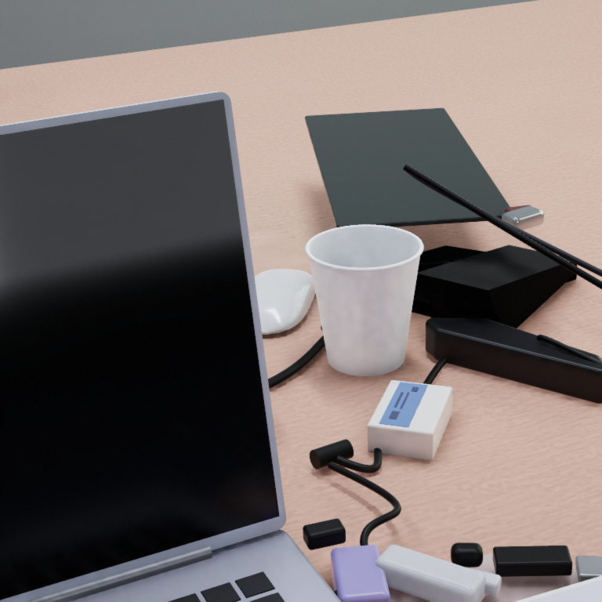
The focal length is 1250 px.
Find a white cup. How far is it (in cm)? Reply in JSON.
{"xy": [361, 328], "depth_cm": 85.9}
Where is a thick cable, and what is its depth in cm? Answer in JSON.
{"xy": [308, 358], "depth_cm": 89.7}
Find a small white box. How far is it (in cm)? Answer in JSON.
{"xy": [419, 432], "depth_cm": 77.0}
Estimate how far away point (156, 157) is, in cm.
60.8
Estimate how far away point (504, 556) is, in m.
0.651
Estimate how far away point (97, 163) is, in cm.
59.6
